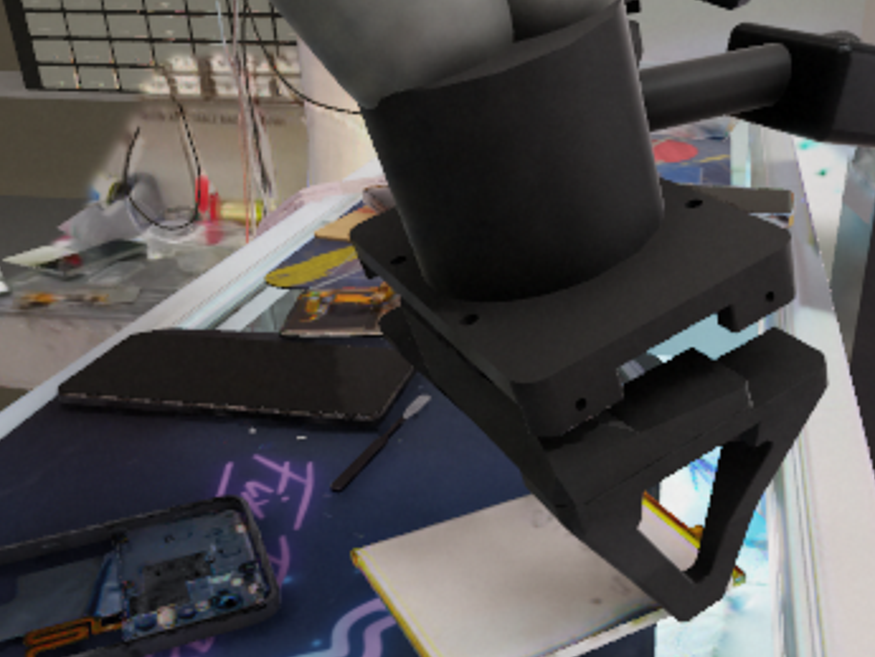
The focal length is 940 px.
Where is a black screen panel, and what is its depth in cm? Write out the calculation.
Location: (183, 358)
Edges: (89, 363), (400, 384)
Apparent size = sqrt((400 - 89)^2 + (384 - 363)^2) = 312 px
True size: about 16.1 cm
Distance from the camera = focal length * true size / apparent size = 940 * 16.1 / 312 = 48.5 cm
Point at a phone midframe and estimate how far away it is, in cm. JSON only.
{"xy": [199, 541], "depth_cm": 34.9}
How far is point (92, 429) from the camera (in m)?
0.432
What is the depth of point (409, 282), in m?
0.211
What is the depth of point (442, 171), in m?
0.178
